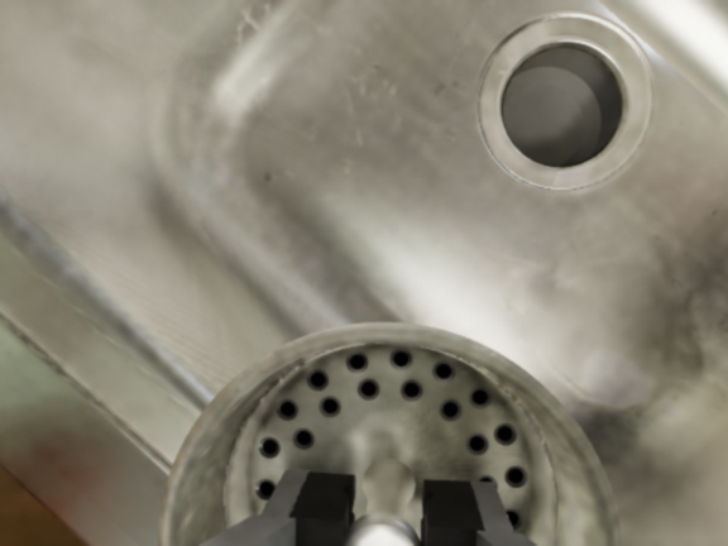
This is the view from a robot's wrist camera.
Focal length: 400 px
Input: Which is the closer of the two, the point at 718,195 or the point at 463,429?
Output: point at 463,429
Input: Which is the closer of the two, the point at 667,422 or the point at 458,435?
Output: point at 458,435
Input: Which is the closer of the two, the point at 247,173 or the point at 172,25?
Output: point at 172,25
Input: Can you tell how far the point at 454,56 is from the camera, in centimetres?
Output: 27
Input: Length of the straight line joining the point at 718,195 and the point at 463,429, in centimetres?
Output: 29
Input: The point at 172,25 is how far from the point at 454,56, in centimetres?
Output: 18
